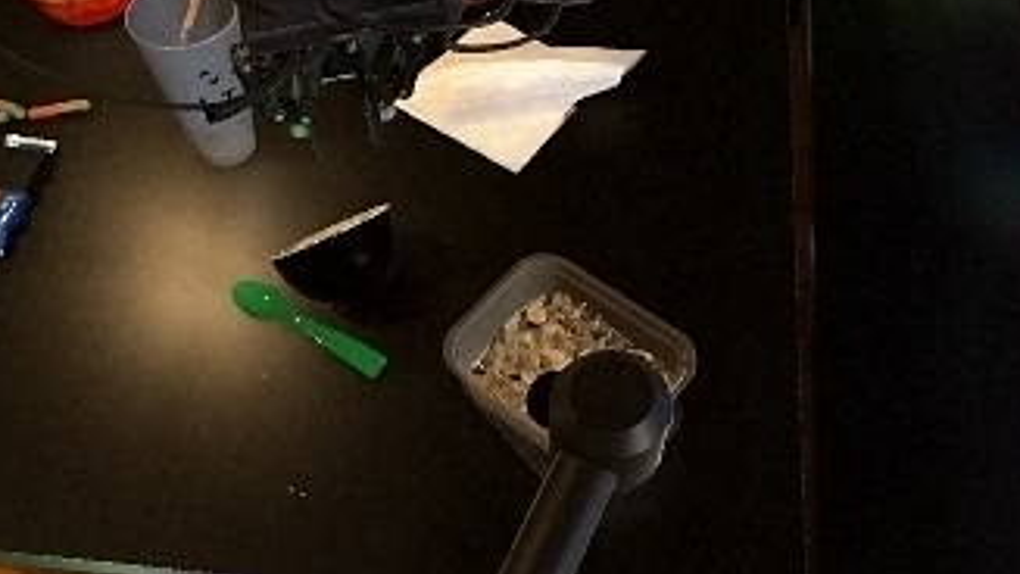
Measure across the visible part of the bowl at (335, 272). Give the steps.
True size ≈ 9.9 cm
Edge pixels: (292, 289), (398, 236)
Size in pixels = √((398 − 292)² + (289 − 236)²) = 119 px
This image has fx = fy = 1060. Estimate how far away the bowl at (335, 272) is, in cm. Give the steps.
Distance = focal length × true size / size in pixels = 1060 × 9.9 / 119 = 88.2 cm
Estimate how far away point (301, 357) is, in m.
0.92
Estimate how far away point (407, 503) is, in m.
0.84
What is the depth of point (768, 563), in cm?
83.0
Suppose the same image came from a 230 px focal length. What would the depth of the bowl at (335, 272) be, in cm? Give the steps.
Distance = focal length × true size / size in pixels = 230 × 9.9 / 119 = 19.1 cm
